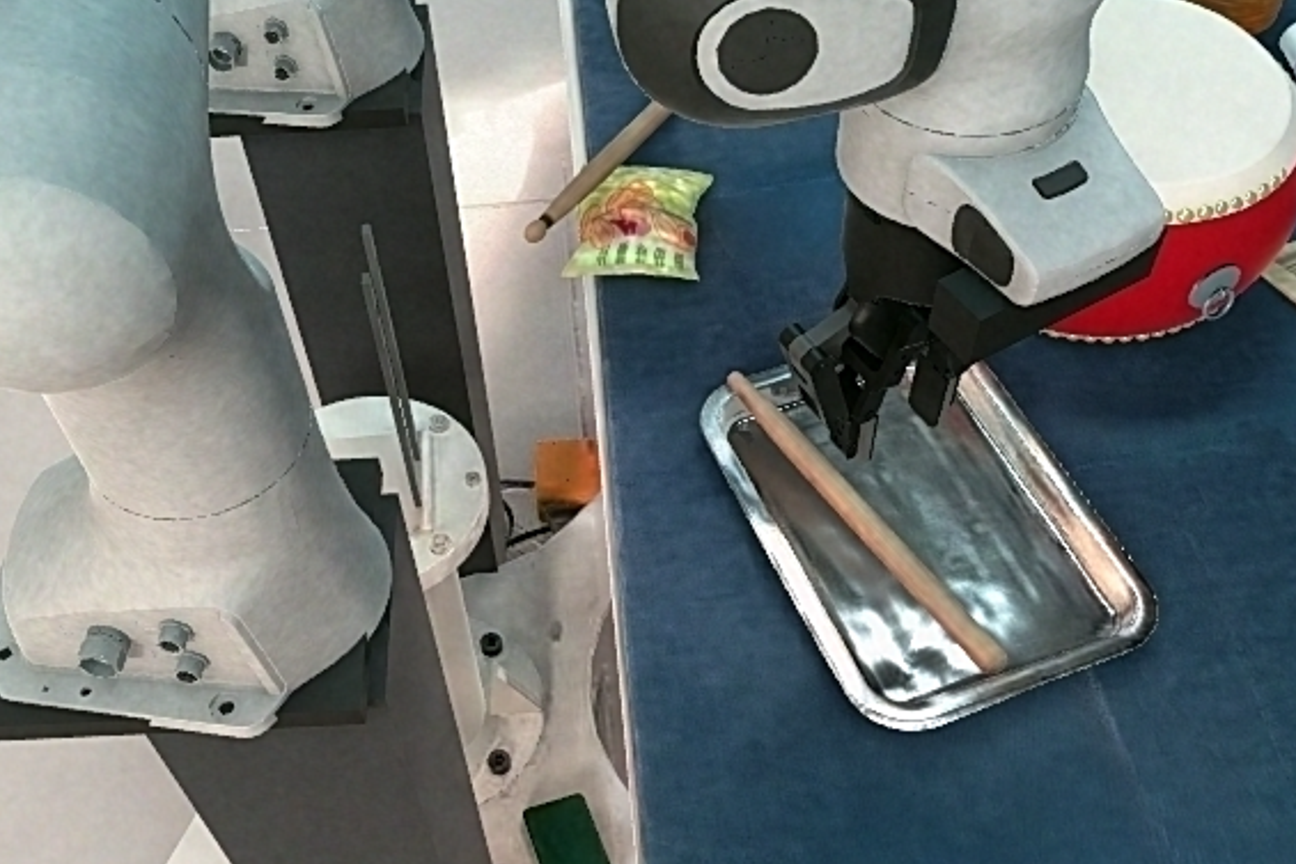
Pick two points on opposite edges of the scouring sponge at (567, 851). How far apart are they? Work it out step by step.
True span ≈ 6.2 cm
Edge pixels: (539, 861), (600, 840)
Span in pixels = √((600 − 539)² + (861 − 840)²) = 65 px
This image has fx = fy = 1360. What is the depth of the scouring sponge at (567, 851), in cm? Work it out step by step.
Depth = focal length × true span ÷ span in pixels = 1360 × 6.2 ÷ 65 = 129.7 cm
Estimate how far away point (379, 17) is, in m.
0.99
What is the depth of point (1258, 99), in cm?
79.2
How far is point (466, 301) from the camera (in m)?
1.31
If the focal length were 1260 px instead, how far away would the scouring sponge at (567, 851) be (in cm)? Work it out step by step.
Depth = focal length × true span ÷ span in pixels = 1260 × 6.2 ÷ 65 = 120.2 cm
